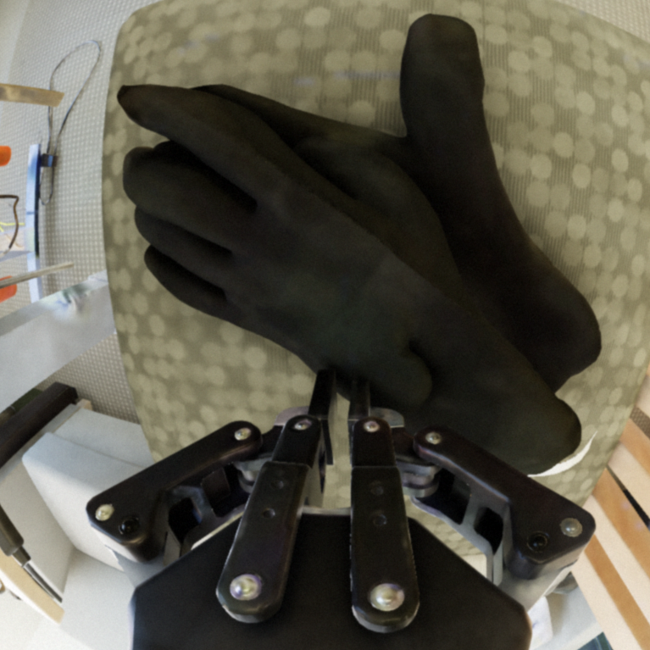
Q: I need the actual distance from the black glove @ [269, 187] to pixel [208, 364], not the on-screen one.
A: As the crow flies, the black glove @ [269, 187] to pixel [208, 364] is 13.5 centimetres.
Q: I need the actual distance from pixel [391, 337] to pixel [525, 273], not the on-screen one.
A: As the crow flies, pixel [391, 337] to pixel [525, 273] is 7.8 centimetres.
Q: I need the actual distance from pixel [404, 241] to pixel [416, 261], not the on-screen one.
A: As the crow flies, pixel [404, 241] to pixel [416, 261] is 0.9 centimetres.
